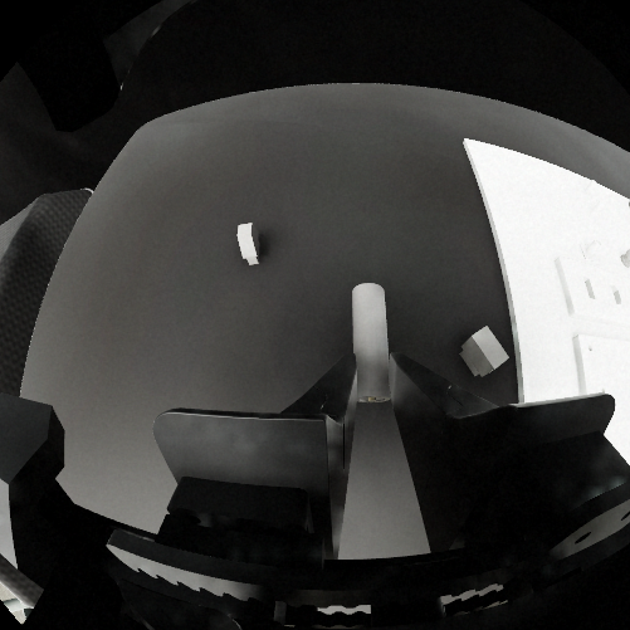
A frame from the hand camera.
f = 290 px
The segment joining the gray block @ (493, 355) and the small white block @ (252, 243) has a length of 0.154 m.
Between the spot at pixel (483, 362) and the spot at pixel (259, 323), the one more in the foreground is the spot at pixel (483, 362).
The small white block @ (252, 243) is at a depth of 0.181 m.
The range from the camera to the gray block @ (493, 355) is 0.129 m.
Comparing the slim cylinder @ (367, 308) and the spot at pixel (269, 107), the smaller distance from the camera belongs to the slim cylinder @ (367, 308).
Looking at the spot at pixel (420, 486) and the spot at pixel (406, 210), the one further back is the spot at pixel (406, 210).
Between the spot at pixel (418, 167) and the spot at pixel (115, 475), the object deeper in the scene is the spot at pixel (418, 167).
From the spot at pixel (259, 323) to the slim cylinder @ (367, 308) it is 0.080 m.
